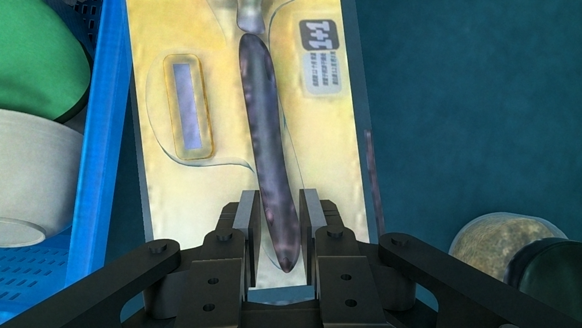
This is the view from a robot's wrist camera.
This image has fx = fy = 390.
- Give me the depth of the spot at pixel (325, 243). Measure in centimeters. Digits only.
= 11.2
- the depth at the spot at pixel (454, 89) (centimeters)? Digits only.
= 33.0
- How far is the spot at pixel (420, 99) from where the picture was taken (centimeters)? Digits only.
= 33.0
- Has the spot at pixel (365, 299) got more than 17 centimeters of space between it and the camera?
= Nope.
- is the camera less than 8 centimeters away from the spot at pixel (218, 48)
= Nope.
